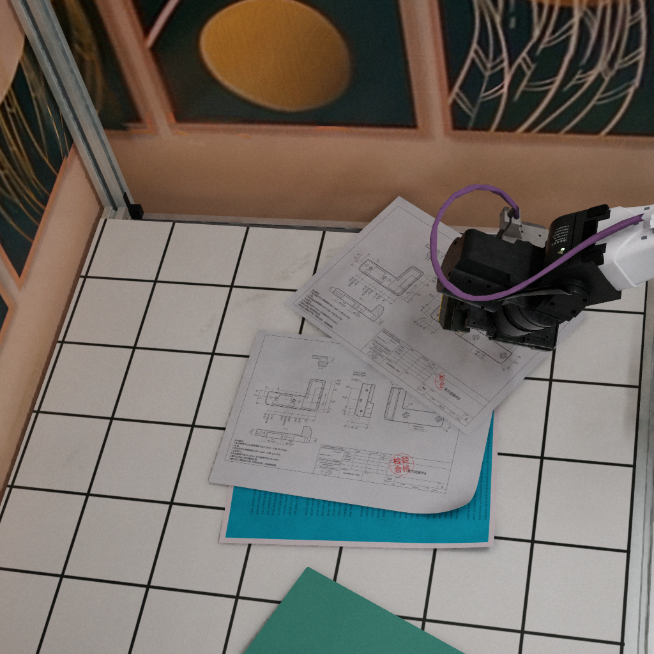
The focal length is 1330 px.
How far off is the white paper sheet at pixel column 350, row 440 from whoever took this picture?
(A) 2.88 meters (B) 10.67 meters (C) 1.49 meters (D) 5.54 meters

C

Does the blue document at pixel column 322, row 522 appear closer to the camera than pixel column 89, row 167 in this picture?
(A) Yes (B) No

A

For this image, determine the depth of pixel column 120, row 380.
(A) 2.98 meters (B) 1.59 meters

B

Estimate the distance that separates pixel column 120, row 380 and the blue document at pixel column 322, row 522.
(A) 0.67 meters (B) 0.32 meters

B

I want to know how far pixel column 103, row 133 is from the camera.
(A) 1.68 meters (B) 3.08 meters

A

Looking at this photo, what's the depth of pixel column 332, row 313?
(A) 1.60 meters (B) 3.32 meters (C) 14.29 meters (D) 6.88 meters

A

Is pixel column 404, row 302 less than 2.6 meters away from where the picture was taken?
(A) Yes (B) No

A

Let me know whether pixel column 106, row 22 is farther from the camera than 1.2 meters.
(A) Yes (B) No

A

